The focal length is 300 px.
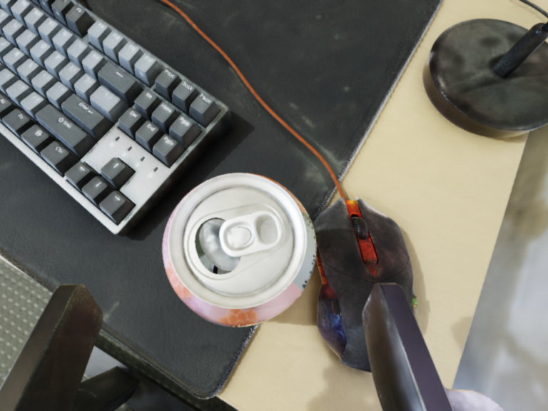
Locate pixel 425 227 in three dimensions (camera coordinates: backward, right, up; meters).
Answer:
(-0.254, 0.122, -0.018)

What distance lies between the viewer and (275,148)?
26.2 cm

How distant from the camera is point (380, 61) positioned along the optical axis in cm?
29.9

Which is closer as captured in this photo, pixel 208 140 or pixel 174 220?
pixel 174 220

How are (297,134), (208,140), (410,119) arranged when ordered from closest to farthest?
(208,140) → (297,134) → (410,119)

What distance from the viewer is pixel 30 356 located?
0.066m

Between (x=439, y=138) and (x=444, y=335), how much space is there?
0.166m

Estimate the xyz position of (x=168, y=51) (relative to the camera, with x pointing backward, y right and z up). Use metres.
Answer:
(-0.285, -0.104, 0.150)

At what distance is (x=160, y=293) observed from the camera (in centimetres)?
21.8

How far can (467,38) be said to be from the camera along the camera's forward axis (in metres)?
0.292

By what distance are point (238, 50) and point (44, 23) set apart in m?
0.170

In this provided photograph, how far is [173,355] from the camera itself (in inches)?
8.12

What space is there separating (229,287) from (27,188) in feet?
0.756

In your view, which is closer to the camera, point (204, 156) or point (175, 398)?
point (204, 156)

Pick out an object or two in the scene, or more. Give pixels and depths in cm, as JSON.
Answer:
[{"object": "red mouse cable", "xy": [270, 111], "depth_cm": 26.7}, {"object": "pink can", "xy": [265, 235], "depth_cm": 11.9}]

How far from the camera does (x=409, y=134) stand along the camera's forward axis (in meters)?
0.280

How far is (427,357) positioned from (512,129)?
0.270 m

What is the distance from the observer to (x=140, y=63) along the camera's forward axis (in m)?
0.235
